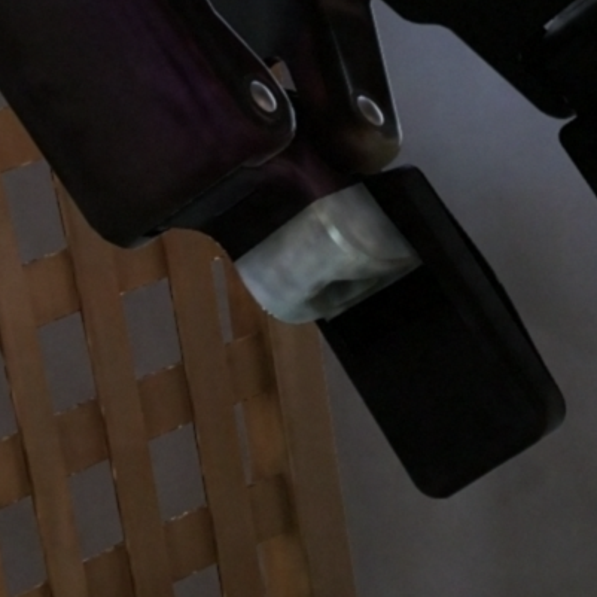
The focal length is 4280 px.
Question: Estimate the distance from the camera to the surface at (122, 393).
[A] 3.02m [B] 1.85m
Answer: B

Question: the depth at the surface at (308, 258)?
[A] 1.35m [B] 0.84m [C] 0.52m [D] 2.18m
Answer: C

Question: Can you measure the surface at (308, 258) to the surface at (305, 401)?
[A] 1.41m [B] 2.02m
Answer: A

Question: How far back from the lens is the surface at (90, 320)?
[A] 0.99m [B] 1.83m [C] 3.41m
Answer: B

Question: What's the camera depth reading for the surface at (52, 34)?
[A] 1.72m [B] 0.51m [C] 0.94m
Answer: B

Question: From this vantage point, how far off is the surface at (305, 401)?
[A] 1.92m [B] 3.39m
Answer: A

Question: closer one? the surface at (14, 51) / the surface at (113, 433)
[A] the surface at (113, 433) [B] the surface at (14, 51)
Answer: B

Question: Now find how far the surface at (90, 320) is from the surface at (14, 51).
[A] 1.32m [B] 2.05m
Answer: A

